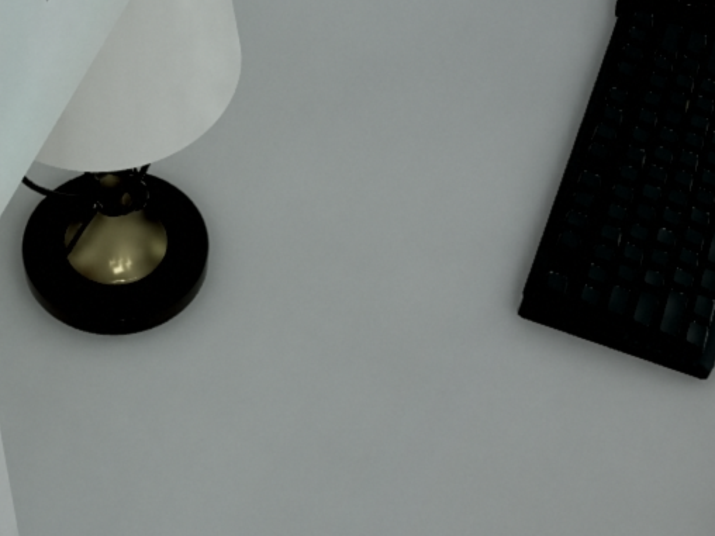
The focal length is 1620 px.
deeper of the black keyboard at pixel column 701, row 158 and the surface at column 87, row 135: black keyboard at pixel column 701, row 158
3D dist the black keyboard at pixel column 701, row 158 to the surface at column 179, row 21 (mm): 496
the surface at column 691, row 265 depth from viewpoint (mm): 1142
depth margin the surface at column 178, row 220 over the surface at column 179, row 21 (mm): 268
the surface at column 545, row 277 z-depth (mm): 1122
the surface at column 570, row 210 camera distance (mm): 1150
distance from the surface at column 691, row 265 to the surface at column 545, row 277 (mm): 109
